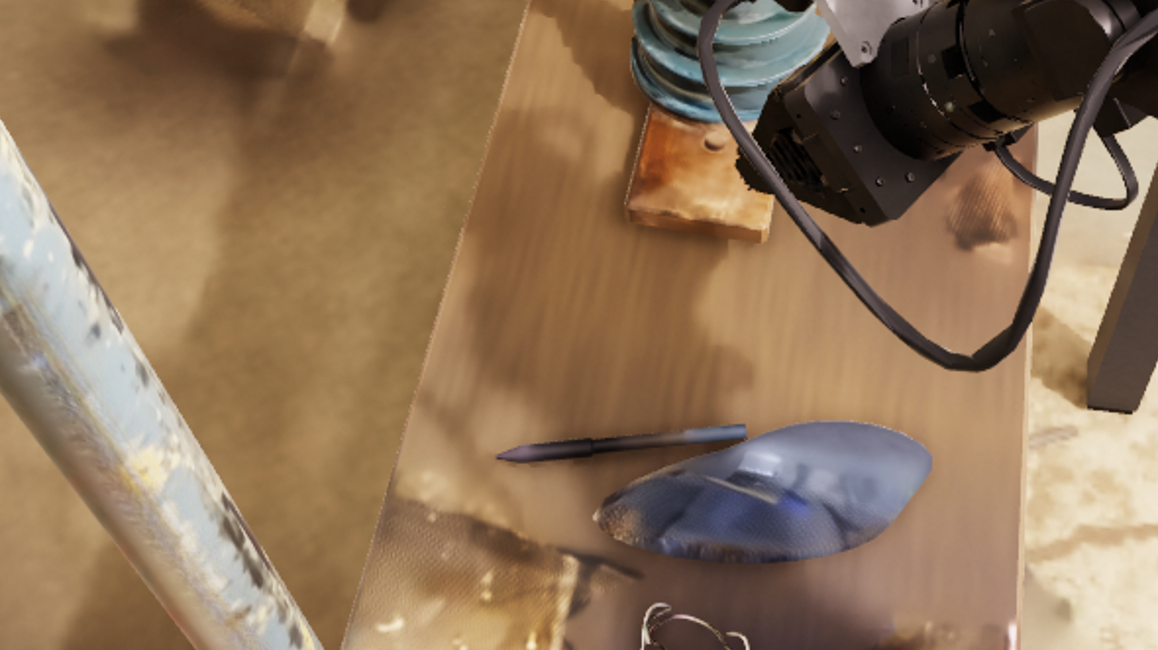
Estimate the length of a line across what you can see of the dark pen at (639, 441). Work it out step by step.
Actual span ≈ 12.4 cm
Edges: (496, 456), (745, 431)
Span in the image = √((745 − 496)² + (456 − 431)²) = 250 px
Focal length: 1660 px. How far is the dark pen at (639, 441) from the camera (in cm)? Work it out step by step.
Distance from the camera = focal length × actual span ÷ span in the image = 1660 × 12.4 ÷ 250 = 82.3 cm
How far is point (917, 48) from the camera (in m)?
0.632
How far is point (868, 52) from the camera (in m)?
0.653
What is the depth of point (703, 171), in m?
0.915
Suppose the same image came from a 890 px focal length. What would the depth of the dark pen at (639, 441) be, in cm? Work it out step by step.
Distance from the camera = focal length × actual span ÷ span in the image = 890 × 12.4 ÷ 250 = 44.1 cm
